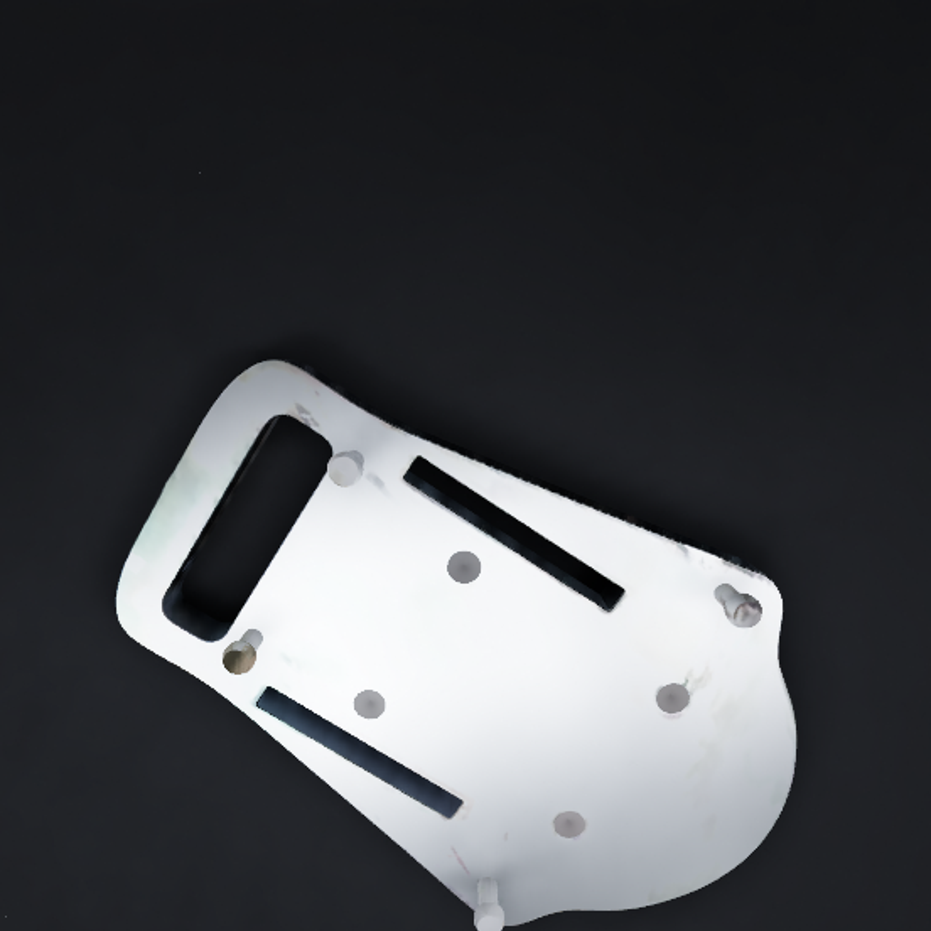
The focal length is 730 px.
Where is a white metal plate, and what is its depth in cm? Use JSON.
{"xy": [665, 780], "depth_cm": 30.0}
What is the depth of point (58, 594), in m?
0.311
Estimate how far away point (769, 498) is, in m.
0.291
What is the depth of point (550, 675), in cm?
29.0
